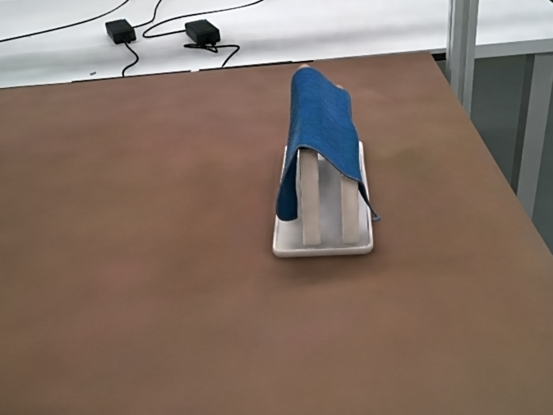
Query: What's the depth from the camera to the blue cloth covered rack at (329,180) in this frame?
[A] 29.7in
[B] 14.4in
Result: [A] 29.7in
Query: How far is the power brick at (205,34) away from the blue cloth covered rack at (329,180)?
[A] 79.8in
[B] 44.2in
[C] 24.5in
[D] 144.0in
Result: [C] 24.5in
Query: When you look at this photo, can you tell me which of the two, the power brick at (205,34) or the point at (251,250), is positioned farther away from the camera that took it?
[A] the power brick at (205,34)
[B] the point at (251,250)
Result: [A] the power brick at (205,34)
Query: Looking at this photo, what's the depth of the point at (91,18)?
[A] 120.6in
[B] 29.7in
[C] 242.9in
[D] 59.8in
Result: [D] 59.8in
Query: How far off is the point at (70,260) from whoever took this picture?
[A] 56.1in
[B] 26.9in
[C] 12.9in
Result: [B] 26.9in
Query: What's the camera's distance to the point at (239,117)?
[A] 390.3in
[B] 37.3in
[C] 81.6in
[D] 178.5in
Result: [B] 37.3in
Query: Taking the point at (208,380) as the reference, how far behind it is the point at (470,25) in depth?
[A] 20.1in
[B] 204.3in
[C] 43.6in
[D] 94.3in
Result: [A] 20.1in
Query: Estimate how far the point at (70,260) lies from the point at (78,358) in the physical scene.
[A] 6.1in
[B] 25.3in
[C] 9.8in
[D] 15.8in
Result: [A] 6.1in
